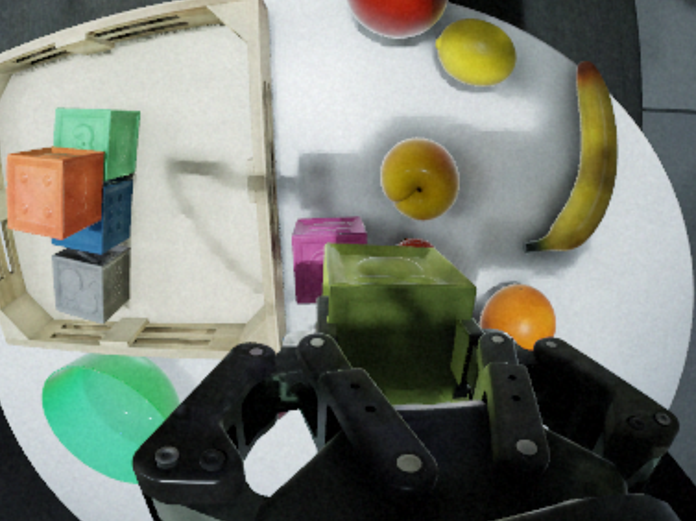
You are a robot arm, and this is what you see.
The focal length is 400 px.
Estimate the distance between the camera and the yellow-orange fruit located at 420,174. The camera is 265 millimetres from the yellow-orange fruit located at 420,174.
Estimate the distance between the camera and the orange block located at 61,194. The camera is 202 millimetres from the orange block located at 61,194.
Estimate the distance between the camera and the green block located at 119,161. The camera is 273 millimetres from the green block located at 119,161.
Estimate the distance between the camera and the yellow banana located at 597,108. The camera is 277 millimetres from the yellow banana located at 597,108.
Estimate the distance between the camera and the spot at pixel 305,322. The camera is 361 millimetres from the spot at pixel 305,322.
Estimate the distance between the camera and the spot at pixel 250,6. The camera is 225 millimetres from the spot at pixel 250,6.
